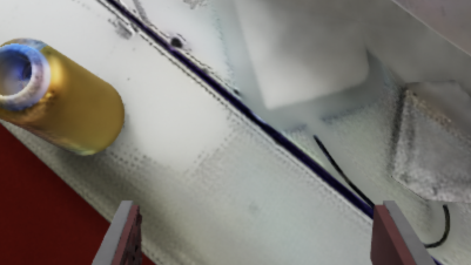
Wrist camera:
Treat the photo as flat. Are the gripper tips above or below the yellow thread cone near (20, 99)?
Below

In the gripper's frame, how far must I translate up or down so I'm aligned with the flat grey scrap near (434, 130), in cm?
2.7 cm down

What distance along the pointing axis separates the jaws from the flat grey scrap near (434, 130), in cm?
15.6 cm

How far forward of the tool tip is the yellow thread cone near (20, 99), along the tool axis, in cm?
8.0 cm

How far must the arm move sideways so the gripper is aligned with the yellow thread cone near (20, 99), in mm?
100 mm to the left

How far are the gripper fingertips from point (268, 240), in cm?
16.4 cm

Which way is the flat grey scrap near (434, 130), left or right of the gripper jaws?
Right

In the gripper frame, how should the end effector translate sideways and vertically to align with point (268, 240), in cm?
1.3 cm to the right, then 8.9 cm down

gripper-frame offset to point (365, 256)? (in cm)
6.9 cm to the right, then 9.4 cm down, then 13.0 cm forward

